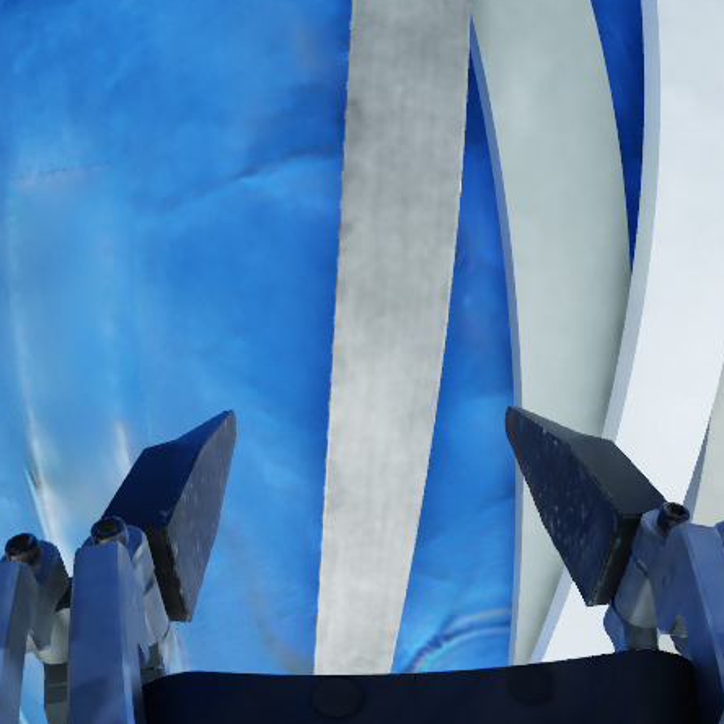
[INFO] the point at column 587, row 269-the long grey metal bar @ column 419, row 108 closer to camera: long grey metal bar @ column 419, row 108
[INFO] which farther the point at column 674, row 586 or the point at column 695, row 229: point at column 695, row 229
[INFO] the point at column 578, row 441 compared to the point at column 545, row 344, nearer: point at column 578, row 441
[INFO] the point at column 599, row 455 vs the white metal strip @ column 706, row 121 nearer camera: point at column 599, row 455
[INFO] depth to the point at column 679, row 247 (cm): 16
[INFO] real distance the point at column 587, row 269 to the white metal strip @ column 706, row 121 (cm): 8
